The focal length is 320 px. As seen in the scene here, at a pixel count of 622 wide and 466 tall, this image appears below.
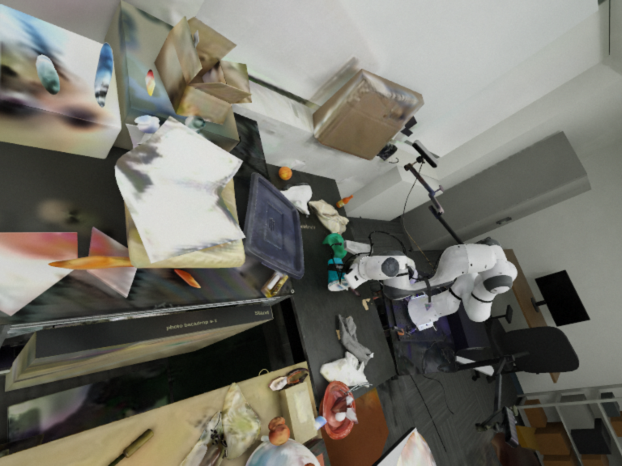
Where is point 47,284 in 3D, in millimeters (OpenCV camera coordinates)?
(-537, 106, 733)

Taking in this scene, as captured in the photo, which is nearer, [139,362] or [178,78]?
[178,78]

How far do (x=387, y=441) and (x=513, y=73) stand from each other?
8.909 feet

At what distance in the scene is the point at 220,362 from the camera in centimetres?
171.8

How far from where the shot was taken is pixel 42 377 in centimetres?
112.5

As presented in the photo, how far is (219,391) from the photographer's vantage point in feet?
2.996

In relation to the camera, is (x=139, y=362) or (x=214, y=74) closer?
(x=214, y=74)

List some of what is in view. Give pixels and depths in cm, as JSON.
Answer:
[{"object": "open carton", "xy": [206, 48], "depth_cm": 95.5}, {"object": "flat carton", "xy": [356, 114], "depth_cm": 170.6}, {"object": "grey towel", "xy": [344, 325], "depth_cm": 133.0}, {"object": "grey-blue bin lid", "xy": [262, 223], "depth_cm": 111.8}]

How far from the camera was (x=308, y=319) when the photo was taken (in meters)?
1.245

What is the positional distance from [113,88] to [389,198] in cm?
220.5

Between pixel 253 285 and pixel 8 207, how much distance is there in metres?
0.583

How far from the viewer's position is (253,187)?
3.749ft

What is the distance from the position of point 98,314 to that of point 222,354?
1073 millimetres

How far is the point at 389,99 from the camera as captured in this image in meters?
1.714

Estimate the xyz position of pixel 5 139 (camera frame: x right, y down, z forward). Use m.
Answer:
(-0.663, -0.206, 0.791)

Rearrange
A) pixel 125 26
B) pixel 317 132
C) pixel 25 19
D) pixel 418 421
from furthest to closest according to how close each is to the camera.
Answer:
pixel 418 421, pixel 317 132, pixel 125 26, pixel 25 19

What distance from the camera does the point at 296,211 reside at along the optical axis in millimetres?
1338

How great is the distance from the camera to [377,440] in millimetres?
2146
